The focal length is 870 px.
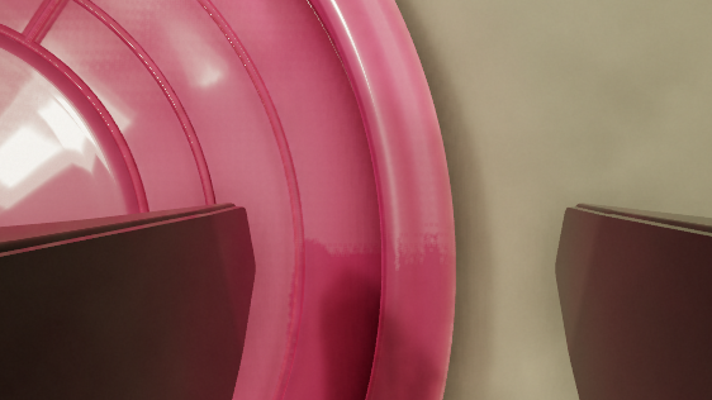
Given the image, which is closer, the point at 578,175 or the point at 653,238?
the point at 653,238

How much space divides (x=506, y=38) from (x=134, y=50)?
0.194ft

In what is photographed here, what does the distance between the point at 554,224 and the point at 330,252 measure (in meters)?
0.035

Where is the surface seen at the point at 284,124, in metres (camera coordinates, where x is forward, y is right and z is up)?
(0.138, -0.011, 0.012)

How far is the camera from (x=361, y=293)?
13.4cm

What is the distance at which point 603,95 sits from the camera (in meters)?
0.137

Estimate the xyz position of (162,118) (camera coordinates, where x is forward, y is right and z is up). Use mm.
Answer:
(140, -30, 13)

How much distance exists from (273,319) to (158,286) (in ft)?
0.208

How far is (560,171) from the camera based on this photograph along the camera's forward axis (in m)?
0.136

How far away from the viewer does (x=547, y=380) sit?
0.435ft

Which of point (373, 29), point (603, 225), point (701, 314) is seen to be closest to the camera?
point (701, 314)

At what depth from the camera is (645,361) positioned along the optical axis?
7.4 cm

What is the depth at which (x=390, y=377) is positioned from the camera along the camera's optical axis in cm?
11.9

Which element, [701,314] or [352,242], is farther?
[352,242]

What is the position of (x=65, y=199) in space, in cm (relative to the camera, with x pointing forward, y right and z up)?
(13.9, -4.5, 0.0)

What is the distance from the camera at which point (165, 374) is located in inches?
2.97

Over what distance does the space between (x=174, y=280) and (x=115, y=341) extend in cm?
1.4

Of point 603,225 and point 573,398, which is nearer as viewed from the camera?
point 603,225

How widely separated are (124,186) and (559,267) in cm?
6.9

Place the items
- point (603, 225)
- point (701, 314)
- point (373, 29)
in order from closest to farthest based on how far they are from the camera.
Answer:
point (701, 314)
point (603, 225)
point (373, 29)

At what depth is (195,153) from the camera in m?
0.139

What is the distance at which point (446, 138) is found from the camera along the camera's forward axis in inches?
5.43
